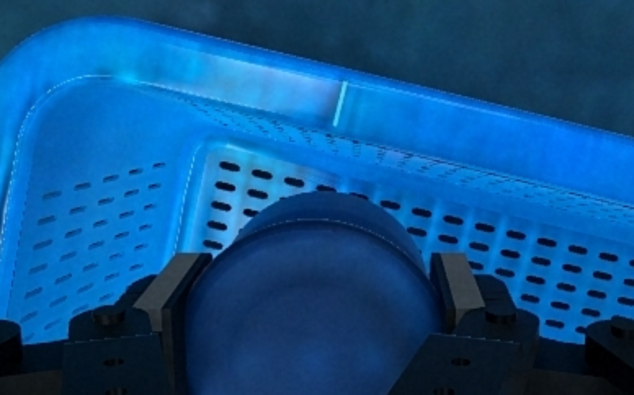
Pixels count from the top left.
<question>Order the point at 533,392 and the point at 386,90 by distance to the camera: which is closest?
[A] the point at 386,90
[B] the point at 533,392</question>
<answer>[B] the point at 533,392</answer>
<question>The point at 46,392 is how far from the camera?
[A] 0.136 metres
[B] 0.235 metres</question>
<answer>[A] 0.136 metres</answer>
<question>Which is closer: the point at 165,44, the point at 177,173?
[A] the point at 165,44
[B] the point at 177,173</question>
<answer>[A] the point at 165,44</answer>
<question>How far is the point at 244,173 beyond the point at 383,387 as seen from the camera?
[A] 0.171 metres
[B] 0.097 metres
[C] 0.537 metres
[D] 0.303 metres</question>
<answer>[A] 0.171 metres</answer>
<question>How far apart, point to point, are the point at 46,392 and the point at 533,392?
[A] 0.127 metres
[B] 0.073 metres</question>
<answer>[B] 0.073 metres</answer>
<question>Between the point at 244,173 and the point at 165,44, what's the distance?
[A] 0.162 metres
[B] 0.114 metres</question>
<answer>[B] 0.114 metres</answer>
